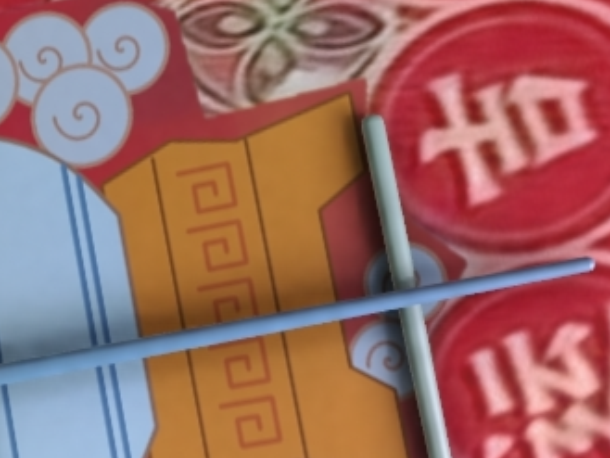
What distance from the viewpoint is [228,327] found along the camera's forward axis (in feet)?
0.680

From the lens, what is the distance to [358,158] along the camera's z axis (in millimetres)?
217

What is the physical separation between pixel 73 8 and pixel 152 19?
25 mm

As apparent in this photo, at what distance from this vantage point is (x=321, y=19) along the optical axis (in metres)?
0.219

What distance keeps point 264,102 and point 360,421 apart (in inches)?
3.72

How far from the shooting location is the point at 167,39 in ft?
0.730

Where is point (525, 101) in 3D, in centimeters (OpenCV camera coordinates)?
(6.1, -3.6, 21.4)

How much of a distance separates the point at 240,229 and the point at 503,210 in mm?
74

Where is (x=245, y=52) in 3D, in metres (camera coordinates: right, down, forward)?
(-0.017, -0.051, 0.221)

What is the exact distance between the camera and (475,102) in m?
0.215

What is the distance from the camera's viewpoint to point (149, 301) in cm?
22.0

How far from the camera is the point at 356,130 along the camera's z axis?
0.714ft

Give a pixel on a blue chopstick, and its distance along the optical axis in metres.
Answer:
(88, 355), 0.210 metres

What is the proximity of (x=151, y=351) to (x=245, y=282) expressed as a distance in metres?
0.033

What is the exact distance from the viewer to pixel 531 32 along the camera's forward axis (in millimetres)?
215
